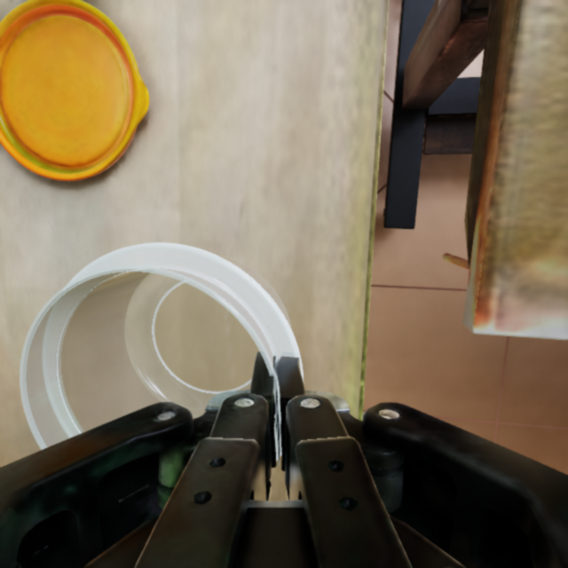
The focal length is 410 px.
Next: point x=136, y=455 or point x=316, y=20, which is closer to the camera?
point x=136, y=455
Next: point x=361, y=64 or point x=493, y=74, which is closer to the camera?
point x=361, y=64
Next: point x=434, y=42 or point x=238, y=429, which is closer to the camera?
point x=238, y=429
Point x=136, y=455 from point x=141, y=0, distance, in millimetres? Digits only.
195
